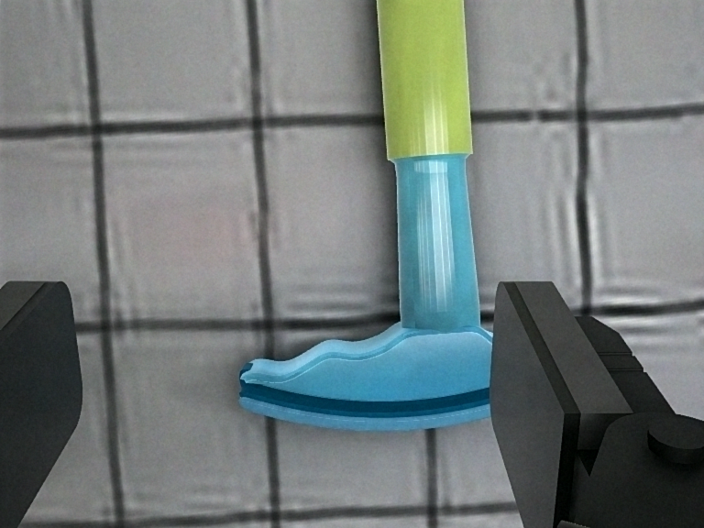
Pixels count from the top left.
I'd like the distance from the camera to the surface at [424, 24]. Answer: 0.180 metres.
Which one is closer to the lens, the surface at [435, 417] or the surface at [683, 487], in this image? Answer: The surface at [683, 487].
Depth of the surface at [469, 343] from the viewer? Answer: 0.186 metres.
Which one is closer up, the surface at [426, 334] or the surface at [5, 381]? Answer: The surface at [5, 381].
What's the range from the camera to the surface at [390, 399]? Answer: 0.186 metres.
What is the direct line distance between the surface at [469, 343] and the surface at [426, 334]? Answer: 0.010 metres.
I want to know how far the surface at [424, 24] is from the surface at [390, 399]. Answer: 0.081 metres.
